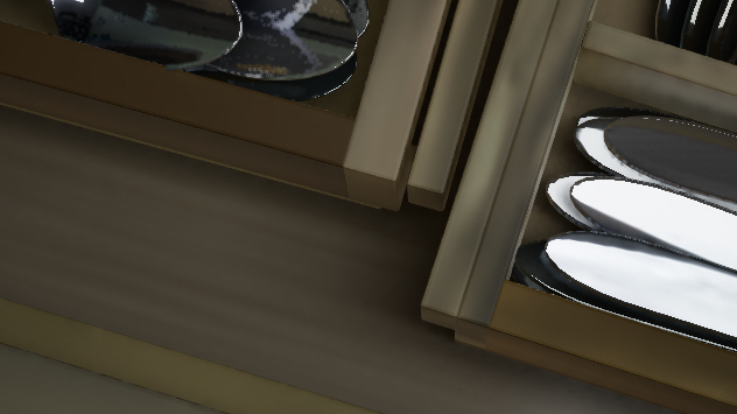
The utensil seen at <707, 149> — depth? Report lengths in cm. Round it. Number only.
90
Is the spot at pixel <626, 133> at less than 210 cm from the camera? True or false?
True
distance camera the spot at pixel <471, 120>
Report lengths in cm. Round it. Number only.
94
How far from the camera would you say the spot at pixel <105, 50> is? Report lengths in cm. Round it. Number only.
87
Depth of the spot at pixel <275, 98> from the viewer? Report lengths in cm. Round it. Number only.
87
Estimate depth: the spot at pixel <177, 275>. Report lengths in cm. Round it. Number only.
93
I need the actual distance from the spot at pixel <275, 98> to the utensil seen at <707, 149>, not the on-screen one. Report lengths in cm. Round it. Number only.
11
